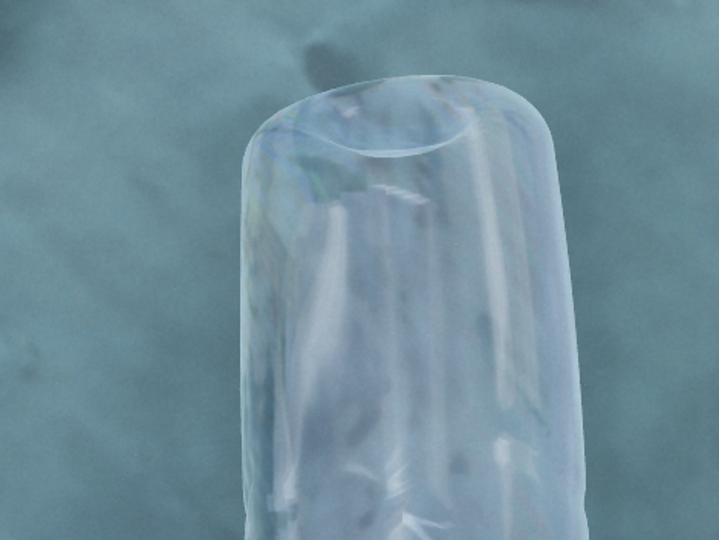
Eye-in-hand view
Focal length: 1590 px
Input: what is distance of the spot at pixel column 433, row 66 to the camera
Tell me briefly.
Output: 12.5 inches, roughly.
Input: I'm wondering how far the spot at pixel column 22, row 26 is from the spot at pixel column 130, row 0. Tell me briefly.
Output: roughly 0.9 inches
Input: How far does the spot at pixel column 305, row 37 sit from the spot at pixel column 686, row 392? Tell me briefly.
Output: About 3.9 inches, straight-line.
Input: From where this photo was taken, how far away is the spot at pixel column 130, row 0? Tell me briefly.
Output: It's about 12.5 inches away.
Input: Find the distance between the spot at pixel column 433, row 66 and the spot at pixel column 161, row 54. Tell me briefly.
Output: It comes to 2.1 inches.
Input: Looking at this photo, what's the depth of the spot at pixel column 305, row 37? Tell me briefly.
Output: Looks like 12.5 inches.
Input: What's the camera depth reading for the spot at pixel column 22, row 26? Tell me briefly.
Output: The depth is 12.4 inches.
